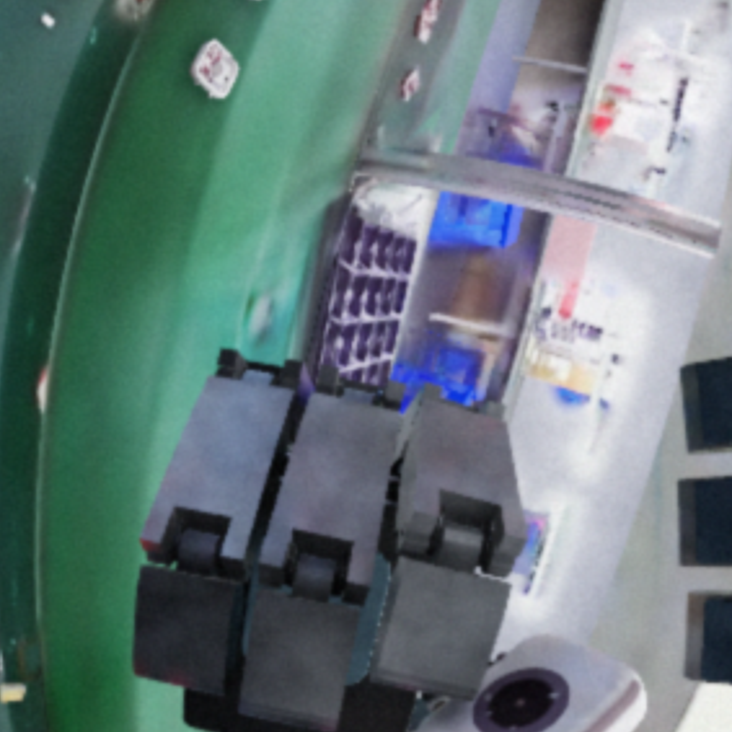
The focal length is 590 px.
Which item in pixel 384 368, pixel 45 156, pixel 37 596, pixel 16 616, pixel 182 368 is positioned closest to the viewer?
pixel 45 156

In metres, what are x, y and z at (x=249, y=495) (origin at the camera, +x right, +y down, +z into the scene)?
(-0.029, 0.031, 0.142)

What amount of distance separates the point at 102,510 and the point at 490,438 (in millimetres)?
462

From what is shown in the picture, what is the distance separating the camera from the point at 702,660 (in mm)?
119

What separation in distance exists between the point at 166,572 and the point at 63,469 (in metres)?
0.391

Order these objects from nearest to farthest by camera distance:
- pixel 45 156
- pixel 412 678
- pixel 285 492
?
pixel 412 678, pixel 285 492, pixel 45 156

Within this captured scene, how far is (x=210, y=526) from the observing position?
141mm

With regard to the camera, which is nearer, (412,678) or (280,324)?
(412,678)

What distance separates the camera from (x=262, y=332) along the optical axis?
71.2 centimetres

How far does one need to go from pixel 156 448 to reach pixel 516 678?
1.684ft

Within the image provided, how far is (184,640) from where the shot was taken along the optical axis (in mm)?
124

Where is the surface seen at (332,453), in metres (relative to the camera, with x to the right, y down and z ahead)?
(-0.009, 0.023, 0.153)

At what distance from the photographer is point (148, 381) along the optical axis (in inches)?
21.32

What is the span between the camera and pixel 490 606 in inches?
4.55

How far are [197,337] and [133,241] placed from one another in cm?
14.5

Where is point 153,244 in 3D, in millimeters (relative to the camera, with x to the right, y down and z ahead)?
(-190, -116, 506)

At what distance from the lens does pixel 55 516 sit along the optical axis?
451 mm

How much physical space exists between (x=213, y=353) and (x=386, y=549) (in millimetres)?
458

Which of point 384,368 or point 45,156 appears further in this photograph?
point 384,368

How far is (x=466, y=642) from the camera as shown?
115mm

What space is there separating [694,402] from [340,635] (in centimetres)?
11.0

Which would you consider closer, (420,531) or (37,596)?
(420,531)

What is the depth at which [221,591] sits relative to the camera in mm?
127
